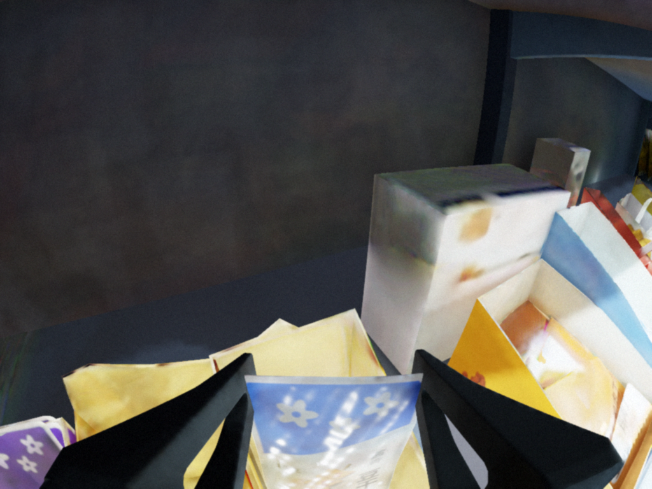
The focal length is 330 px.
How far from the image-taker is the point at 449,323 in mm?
242

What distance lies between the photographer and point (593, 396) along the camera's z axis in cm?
16.9

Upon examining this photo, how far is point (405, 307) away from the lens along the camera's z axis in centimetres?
23.8

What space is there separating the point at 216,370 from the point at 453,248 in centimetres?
15.2

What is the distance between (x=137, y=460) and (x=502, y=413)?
0.071 m

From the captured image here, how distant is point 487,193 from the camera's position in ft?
0.699

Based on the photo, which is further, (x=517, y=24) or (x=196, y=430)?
(x=517, y=24)

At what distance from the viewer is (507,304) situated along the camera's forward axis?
0.240 meters

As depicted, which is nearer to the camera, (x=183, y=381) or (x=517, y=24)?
(x=183, y=381)

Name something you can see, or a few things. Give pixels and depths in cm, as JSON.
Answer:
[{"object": "blue open box", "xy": [604, 255], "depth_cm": 25.5}]

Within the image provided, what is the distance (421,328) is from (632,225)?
391mm

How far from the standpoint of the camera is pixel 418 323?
227 mm

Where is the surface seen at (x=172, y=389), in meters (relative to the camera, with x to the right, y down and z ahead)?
(-0.072, 0.068, 0.133)

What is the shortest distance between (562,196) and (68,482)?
0.321 m

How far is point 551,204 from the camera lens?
225 mm

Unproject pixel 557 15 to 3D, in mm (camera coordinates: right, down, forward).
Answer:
(285, -281, 264)

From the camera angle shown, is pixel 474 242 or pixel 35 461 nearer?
pixel 35 461

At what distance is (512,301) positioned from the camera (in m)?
0.244
